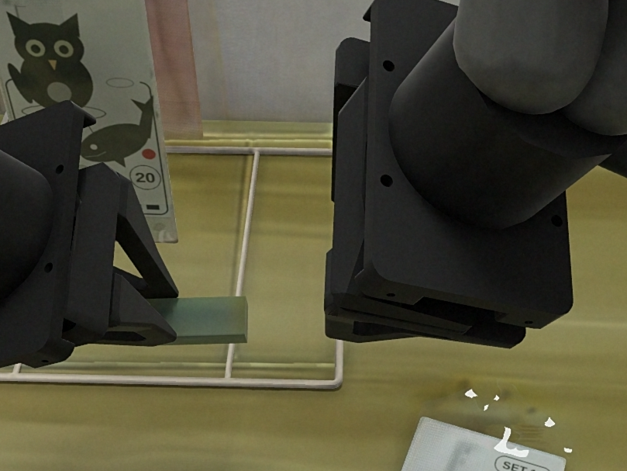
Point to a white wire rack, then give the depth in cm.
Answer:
(325, 383), 59.8 cm

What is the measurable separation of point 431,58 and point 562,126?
1.65 inches

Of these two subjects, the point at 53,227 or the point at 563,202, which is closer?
the point at 563,202

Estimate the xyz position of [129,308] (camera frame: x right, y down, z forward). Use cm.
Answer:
(-7.1, 2.8, 41.0)

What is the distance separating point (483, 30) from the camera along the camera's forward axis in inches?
10.20

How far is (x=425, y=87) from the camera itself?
0.29m

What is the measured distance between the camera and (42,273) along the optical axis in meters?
0.38

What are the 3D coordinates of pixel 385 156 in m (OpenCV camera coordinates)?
(0.021, -0.023, 0.307)

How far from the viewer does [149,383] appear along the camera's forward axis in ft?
1.98

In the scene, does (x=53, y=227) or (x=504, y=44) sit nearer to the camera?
(x=504, y=44)

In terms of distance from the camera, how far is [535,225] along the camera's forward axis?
1.041ft

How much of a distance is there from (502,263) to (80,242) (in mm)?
165

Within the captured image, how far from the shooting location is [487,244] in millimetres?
308

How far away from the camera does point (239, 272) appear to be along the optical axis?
661 millimetres

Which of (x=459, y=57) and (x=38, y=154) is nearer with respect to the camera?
(x=459, y=57)

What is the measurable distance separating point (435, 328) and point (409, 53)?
85mm

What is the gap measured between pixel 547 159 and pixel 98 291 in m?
0.19

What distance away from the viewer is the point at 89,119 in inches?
16.24
